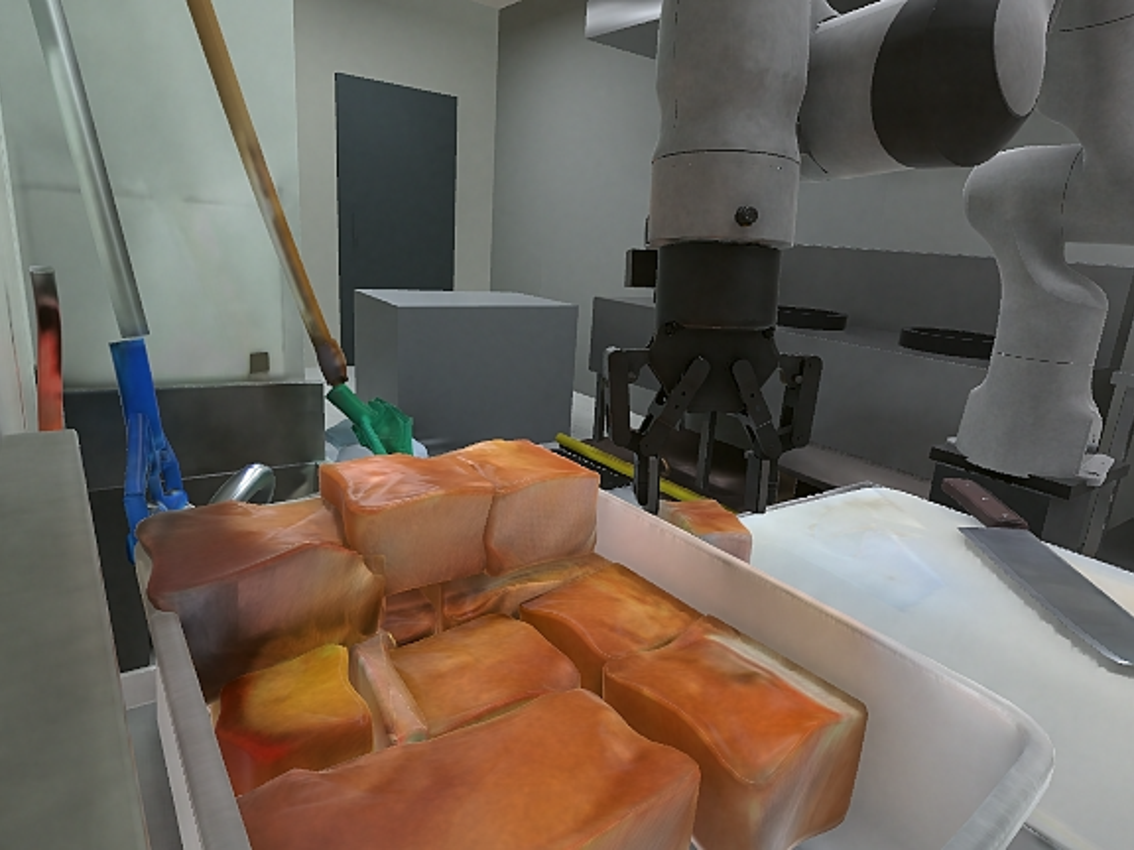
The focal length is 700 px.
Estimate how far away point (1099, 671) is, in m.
0.407
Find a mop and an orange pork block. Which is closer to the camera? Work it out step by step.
Mop: at (125, 296), depth: about 73.3 cm
Orange pork block: at (416, 532), depth: about 35.2 cm
Comparison: 35.2 < 73.3
Closer to the camera: orange pork block
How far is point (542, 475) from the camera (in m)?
0.395
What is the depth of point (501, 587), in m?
0.389
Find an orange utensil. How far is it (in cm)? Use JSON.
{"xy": [44, 278], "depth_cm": 48.0}
